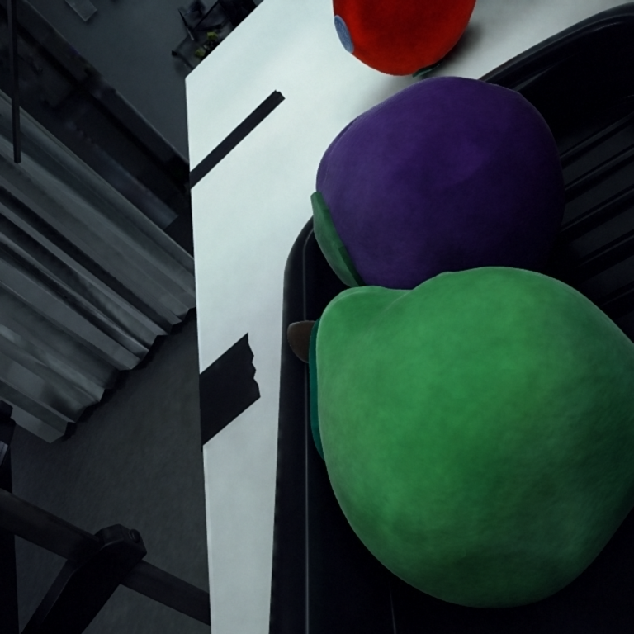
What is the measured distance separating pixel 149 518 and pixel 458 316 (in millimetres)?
1763

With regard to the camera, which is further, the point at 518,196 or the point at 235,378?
the point at 235,378

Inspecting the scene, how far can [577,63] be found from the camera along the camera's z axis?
20.1cm

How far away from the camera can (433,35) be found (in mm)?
302

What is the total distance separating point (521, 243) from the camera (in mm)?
150

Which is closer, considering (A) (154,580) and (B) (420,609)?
(B) (420,609)

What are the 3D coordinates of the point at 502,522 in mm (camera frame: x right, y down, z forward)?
(30, 33, 96)

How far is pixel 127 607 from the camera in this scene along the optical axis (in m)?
1.508

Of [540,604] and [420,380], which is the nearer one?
[420,380]

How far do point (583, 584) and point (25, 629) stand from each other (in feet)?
1.098

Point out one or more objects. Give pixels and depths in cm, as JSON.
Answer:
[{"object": "green pear plushie", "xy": [437, 428], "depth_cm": 9.5}]

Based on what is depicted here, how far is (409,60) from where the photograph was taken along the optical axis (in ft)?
1.036

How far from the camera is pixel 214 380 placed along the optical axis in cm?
27.7

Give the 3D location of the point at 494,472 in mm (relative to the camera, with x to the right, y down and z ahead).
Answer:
(28, 24, 93)

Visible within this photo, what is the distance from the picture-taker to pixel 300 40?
60.4 cm

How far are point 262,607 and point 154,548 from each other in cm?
156.5

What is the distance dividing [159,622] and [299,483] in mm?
1460

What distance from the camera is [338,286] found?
0.227 m
